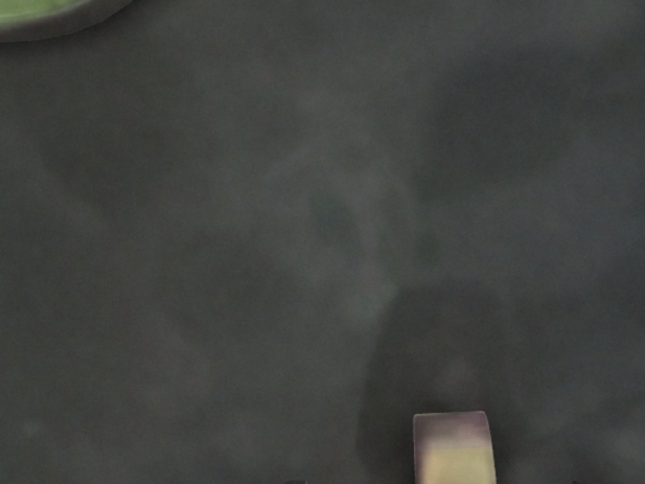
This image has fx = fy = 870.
Seen from the camera, the spot at 142,368 lies at a depth of 6.2 in.
Seen from the camera, the spot at 246,461 lies at a depth of 6.0 in.
Seen from the camera, the spot at 21,248 lies at a depth of 6.4 in.
Seen from the camera, the spot at 429,239 lies at a depth of 6.2 in.
Seen from the camera, the spot at 9,125 lies at a depth of 6.5 in.
Seen from the camera, the spot at 259,28 lies at a depth of 6.5 in.
The spot at 252,164 sits 6.4 in from the camera.
